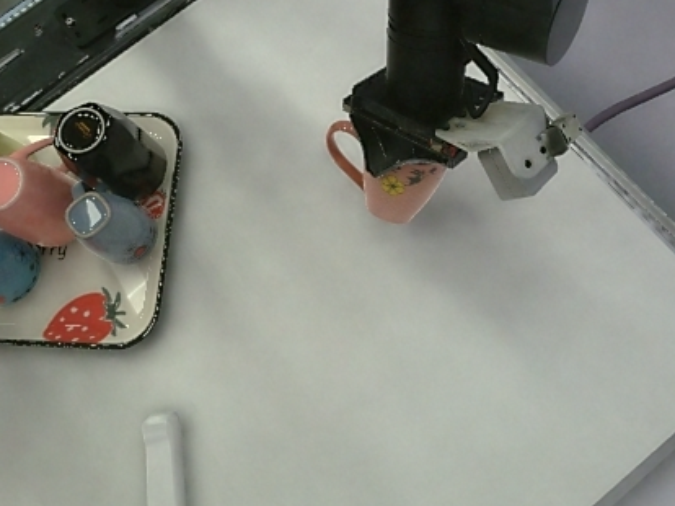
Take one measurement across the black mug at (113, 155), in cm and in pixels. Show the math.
Actual span ≈ 12.8 cm
Opposite edges: (62, 114), (156, 190)
Span in pixels = sqrt((156 - 62)^2 + (190 - 114)^2) = 121 px
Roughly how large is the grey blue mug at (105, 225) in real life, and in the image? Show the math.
Actual span ≈ 10.0 cm
Opposite edges: (66, 210), (154, 244)
Span in pixels = sqrt((154 - 66)^2 + (244 - 210)^2) = 94 px
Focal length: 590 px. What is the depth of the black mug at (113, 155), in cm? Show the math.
Distance = focal length * actual span / span in pixels = 590 * 12.8 / 121 = 62.4 cm
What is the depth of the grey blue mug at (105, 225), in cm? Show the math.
Distance = focal length * actual span / span in pixels = 590 * 10.0 / 94 = 62.8 cm
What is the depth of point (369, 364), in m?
0.597
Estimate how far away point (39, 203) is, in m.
0.589
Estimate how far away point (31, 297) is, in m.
0.648
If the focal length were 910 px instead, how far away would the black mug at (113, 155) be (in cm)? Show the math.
Distance = focal length * actual span / span in pixels = 910 * 12.8 / 121 = 96.3 cm
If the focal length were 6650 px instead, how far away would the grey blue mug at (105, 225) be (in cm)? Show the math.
Distance = focal length * actual span / span in pixels = 6650 * 10.0 / 94 = 707.4 cm
